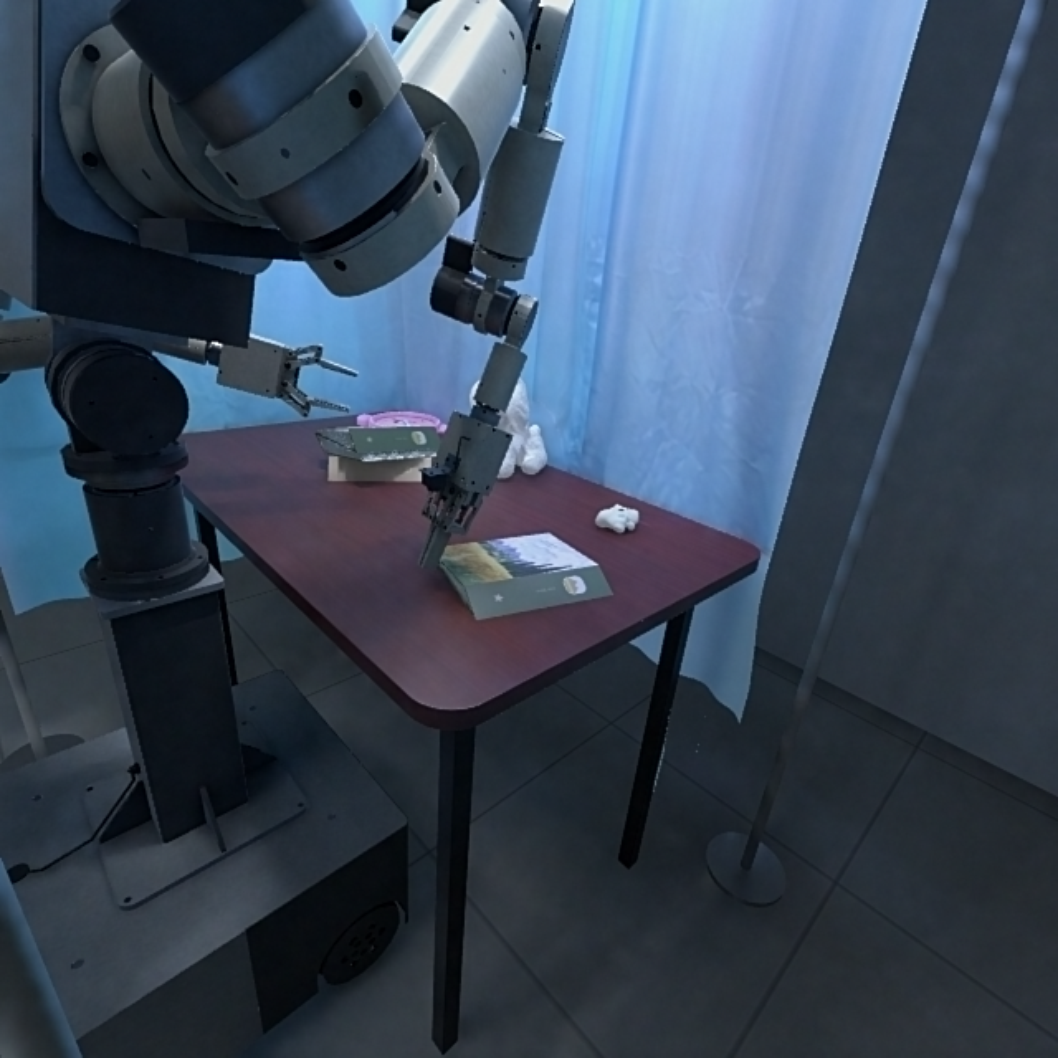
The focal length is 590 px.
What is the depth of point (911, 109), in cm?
139.1
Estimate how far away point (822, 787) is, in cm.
145.2
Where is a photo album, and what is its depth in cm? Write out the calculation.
Position in the image: (485, 564)
Endpoints: (451, 585), (590, 559)
Size in pixels = sqrt((590 - 451)^2 + (585 - 559)^2) = 141 px
Physical size: about 18.9 cm
Distance from the camera = focal length * physical size / size in pixels = 590 * 18.9 / 141 = 79.1 cm
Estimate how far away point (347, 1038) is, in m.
0.908
